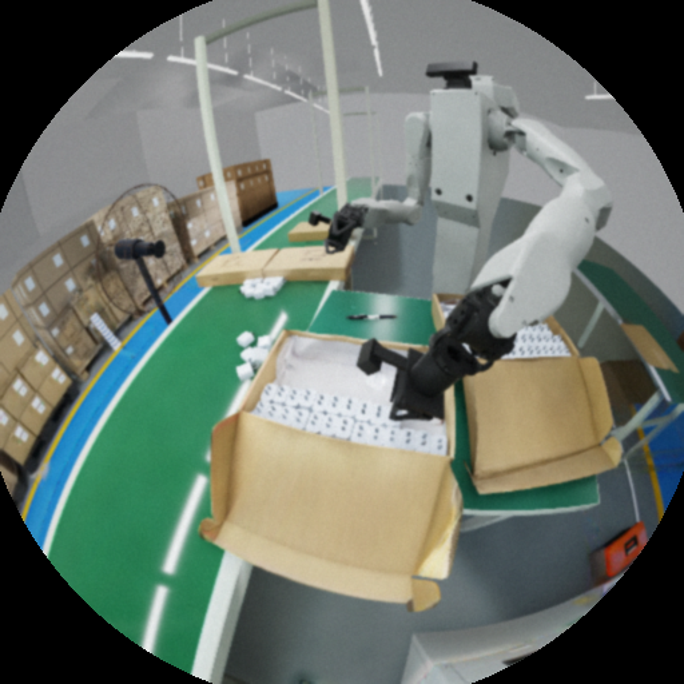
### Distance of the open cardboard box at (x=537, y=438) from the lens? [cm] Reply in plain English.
Along the camera's viewing axis, the open cardboard box at (x=537, y=438) is 36.5 cm out.

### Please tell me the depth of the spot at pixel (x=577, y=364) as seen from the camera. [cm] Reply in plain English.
Along the camera's viewing axis, the spot at pixel (x=577, y=364) is 43.4 cm out.

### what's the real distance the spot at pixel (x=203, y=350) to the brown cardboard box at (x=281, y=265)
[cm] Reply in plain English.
Between the spot at pixel (x=203, y=350) and the brown cardboard box at (x=281, y=265), the distance is 51.0 cm.

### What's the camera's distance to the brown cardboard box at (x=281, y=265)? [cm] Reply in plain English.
The z-distance from the camera to the brown cardboard box at (x=281, y=265) is 105.7 cm.

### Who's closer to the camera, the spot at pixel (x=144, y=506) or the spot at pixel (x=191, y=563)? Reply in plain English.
Comparing how far the spot at pixel (x=144, y=506) and the spot at pixel (x=191, y=563) are from the camera, the nearer is the spot at pixel (x=191, y=563).

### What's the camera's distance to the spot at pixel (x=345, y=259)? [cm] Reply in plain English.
The spot at pixel (x=345, y=259) has a depth from the camera of 102.2 cm.

